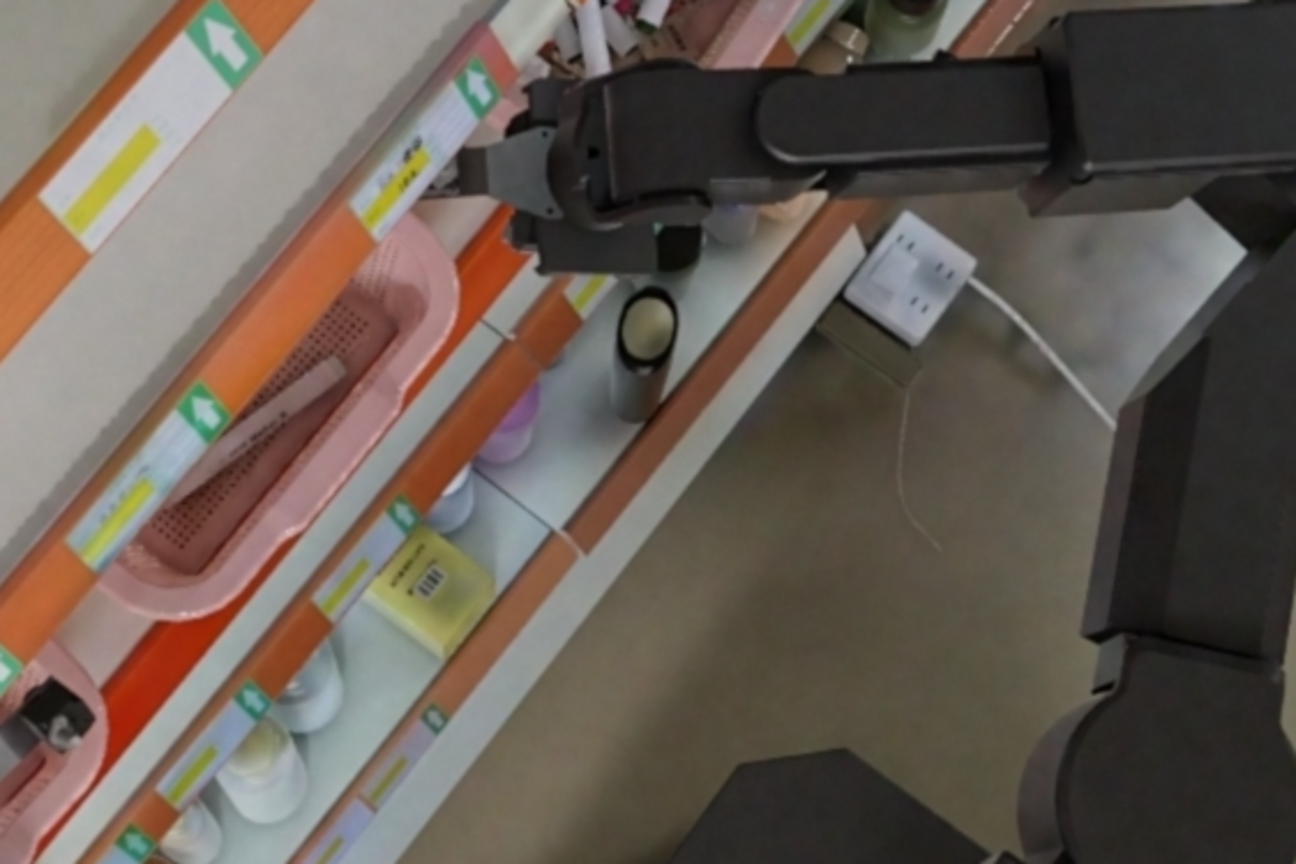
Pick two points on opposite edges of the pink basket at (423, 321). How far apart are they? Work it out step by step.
Actual size ≈ 25.6 cm
Opposite edges: (148, 617), (450, 255)
Size in pixels = √((450 − 148)² + (617 − 255)²) = 471 px
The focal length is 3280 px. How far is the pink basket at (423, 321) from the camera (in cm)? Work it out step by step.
Depth = focal length × actual size ÷ size in pixels = 3280 × 25.6 ÷ 471 = 178.3 cm
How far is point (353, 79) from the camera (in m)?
1.549
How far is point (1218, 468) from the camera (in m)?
1.591
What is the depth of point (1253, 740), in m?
1.547
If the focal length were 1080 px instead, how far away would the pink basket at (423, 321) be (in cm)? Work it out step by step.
Depth = focal length × actual size ÷ size in pixels = 1080 × 25.6 ÷ 471 = 58.7 cm
